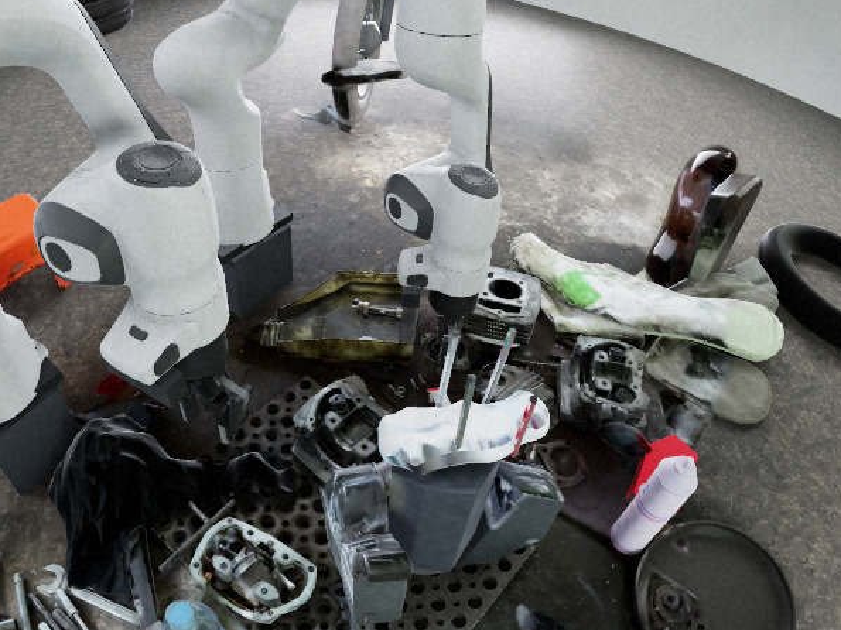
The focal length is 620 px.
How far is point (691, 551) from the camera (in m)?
0.856
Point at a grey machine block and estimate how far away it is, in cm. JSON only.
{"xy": [375, 526], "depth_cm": 61.2}
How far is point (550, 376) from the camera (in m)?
1.076
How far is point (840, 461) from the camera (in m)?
1.023
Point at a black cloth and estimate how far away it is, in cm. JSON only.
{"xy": [106, 504], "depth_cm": 71.3}
